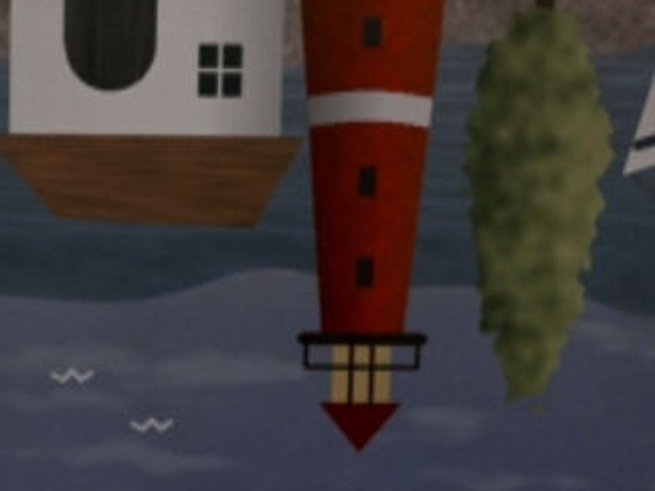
Query: Work out how far the spot at pixel [472, 277] is from the camera's viewpoint. [inches]
Result: 6.5 in
Query: I want to know how far the spot at pixel [189, 320] is from the camera. [inches]
Result: 6.3 in
Query: How far do you reckon the spot at pixel [613, 83] is from the spot at pixel [560, 285] in inches?
Result: 1.0 in
Query: Need depth of the spot at pixel [486, 310] from the camera. [inches]
Result: 6.5 in
Query: What's the camera's distance to the spot at pixel [162, 285] in inches?
Result: 6.3 in
Query: Range to the spot at pixel [560, 285] in inches?
Result: 6.5 in
